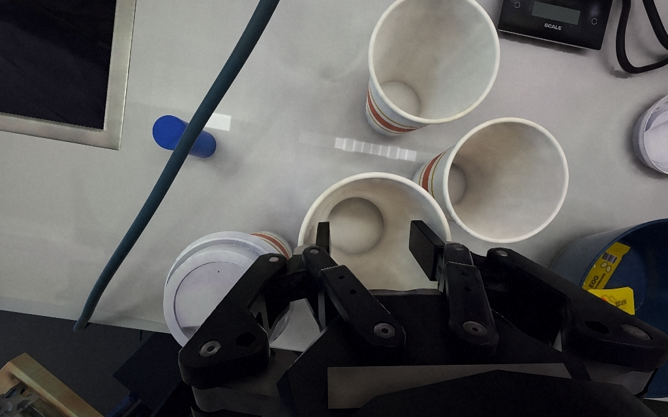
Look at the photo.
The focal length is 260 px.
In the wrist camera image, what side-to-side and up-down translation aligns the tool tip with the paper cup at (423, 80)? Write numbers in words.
Right by seven centimetres, up by eleven centimetres
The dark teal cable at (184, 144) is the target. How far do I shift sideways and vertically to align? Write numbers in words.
Left by twelve centimetres, up by six centimetres
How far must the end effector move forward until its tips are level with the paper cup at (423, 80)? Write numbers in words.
Twelve centimetres
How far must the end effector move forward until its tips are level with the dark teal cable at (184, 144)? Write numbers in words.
Two centimetres
